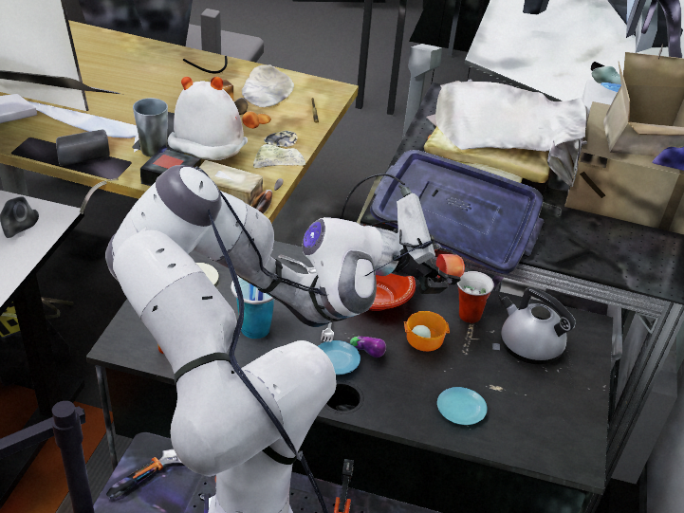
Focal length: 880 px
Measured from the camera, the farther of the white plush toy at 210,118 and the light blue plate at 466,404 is the white plush toy.
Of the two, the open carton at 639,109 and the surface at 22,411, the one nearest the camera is the open carton at 639,109.
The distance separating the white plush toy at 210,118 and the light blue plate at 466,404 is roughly 99 centimetres.
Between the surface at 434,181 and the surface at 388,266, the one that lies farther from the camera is the surface at 434,181.
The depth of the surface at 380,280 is 203 centimetres.
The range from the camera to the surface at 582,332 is 195 centimetres.
